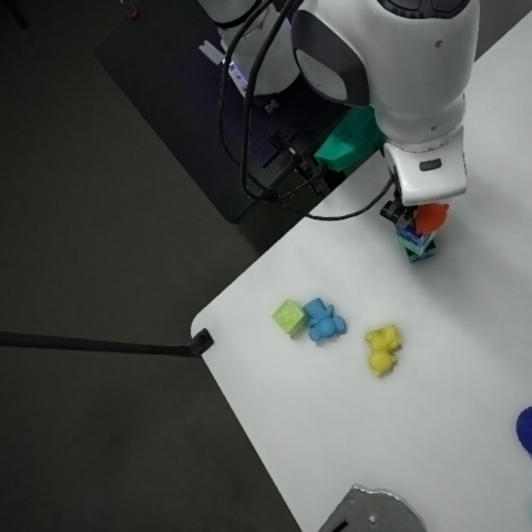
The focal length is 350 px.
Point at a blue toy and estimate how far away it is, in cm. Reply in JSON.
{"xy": [316, 307], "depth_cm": 74.7}
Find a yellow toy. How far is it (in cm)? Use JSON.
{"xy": [381, 355], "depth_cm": 67.7}
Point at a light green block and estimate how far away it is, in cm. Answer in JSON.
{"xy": [286, 319], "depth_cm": 73.8}
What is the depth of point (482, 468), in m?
0.606
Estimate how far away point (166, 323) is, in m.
1.807
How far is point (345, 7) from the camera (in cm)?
28.1
